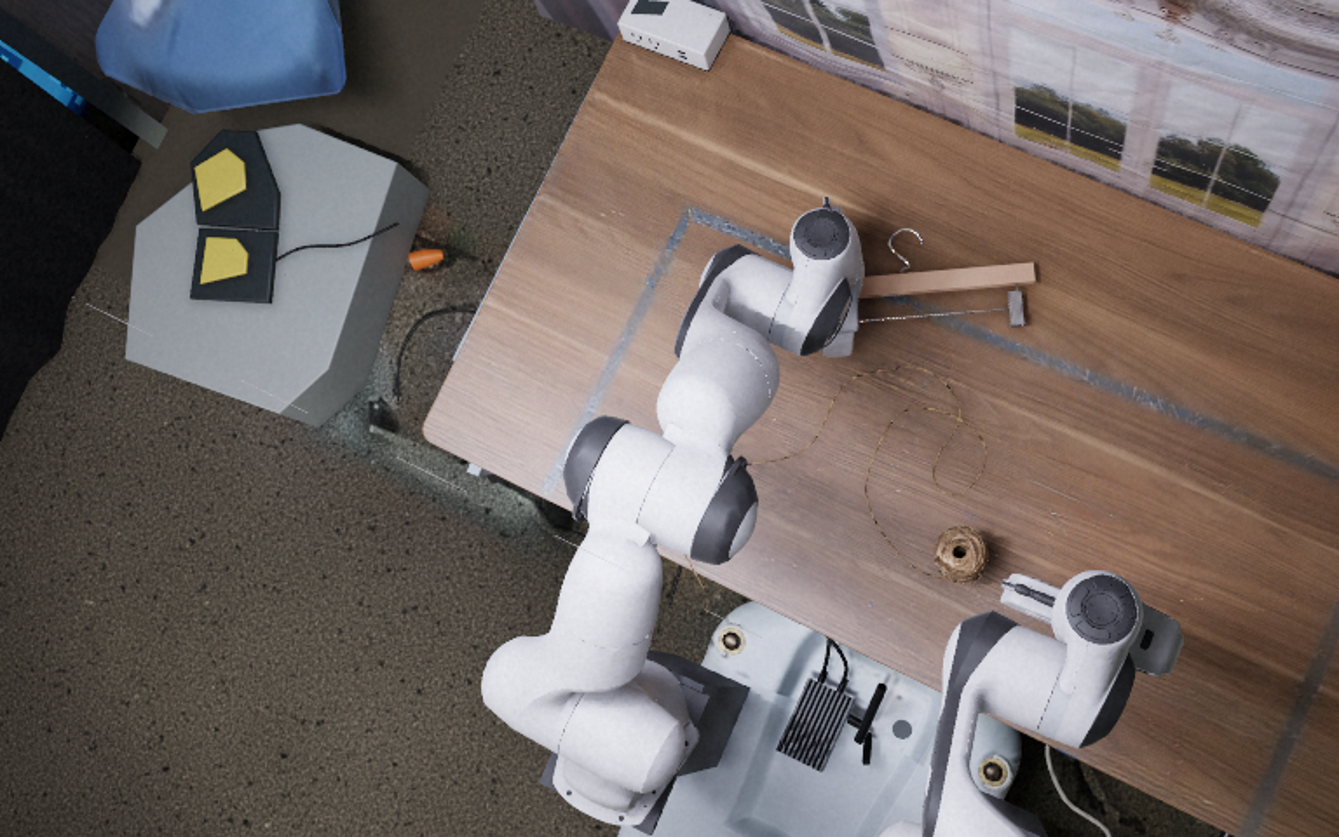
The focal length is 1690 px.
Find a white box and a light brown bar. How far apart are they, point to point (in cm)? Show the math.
White box: at (706, 34), depth ~ 242.3 cm
Light brown bar: at (965, 281), depth ~ 232.3 cm
Gap across the image ~ 50.7 cm
Depth gap = 242.3 - 232.3 = 10.0 cm
Distance = sqrt(gap across the image**2 + depth gap**2) = sqrt(50.7**2 + 10.0**2) = 51.7 cm
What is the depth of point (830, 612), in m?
2.299
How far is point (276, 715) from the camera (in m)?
3.308
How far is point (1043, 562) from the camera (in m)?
2.260
